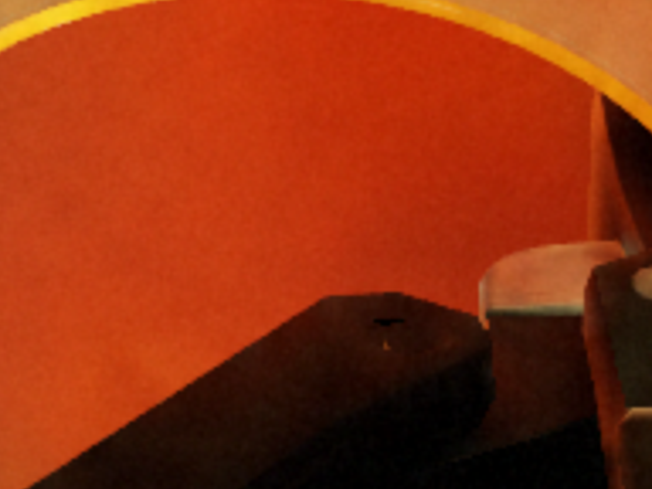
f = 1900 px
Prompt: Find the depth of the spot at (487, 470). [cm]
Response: 11.9 centimeters

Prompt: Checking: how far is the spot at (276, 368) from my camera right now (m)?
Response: 0.117 meters

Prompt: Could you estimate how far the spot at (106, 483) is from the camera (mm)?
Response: 106 millimeters

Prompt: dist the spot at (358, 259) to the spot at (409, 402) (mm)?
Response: 95 millimeters

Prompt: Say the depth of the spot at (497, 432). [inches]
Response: 4.7 inches

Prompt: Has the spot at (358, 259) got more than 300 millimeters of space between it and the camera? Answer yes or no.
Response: no

